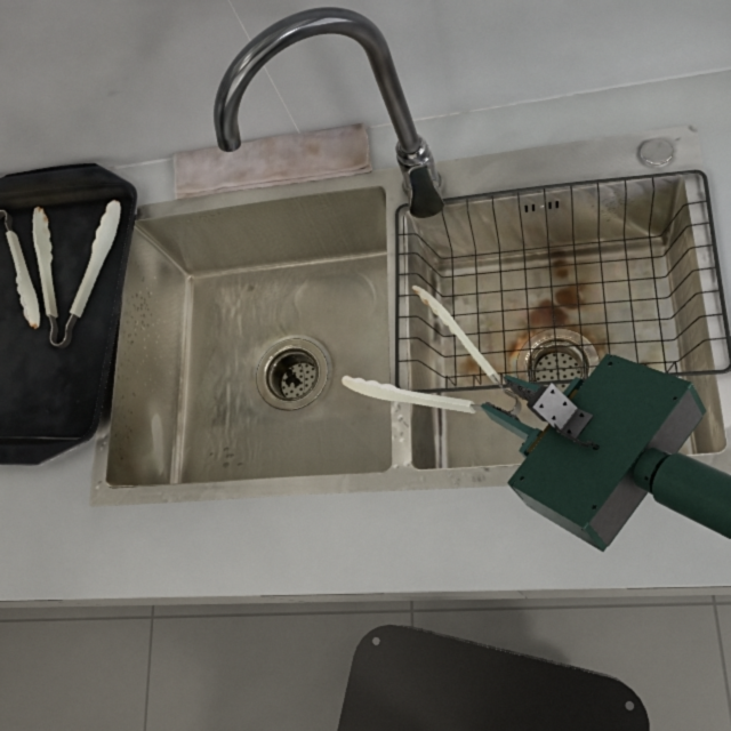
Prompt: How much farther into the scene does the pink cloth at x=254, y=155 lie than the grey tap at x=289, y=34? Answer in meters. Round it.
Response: 0.39 metres

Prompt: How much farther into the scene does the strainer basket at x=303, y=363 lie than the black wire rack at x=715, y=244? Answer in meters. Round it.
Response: 0.33 metres

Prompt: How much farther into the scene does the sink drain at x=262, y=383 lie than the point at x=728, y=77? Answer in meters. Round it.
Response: 0.22 metres

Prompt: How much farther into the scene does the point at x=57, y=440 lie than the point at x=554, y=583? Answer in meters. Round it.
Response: 0.17 metres

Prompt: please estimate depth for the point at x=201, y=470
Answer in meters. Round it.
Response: 1.16 metres

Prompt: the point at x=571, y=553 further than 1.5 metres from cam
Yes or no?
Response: no

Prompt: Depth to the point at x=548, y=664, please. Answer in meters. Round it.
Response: 1.24 metres

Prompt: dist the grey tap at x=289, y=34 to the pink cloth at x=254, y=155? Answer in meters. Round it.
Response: 0.40 metres

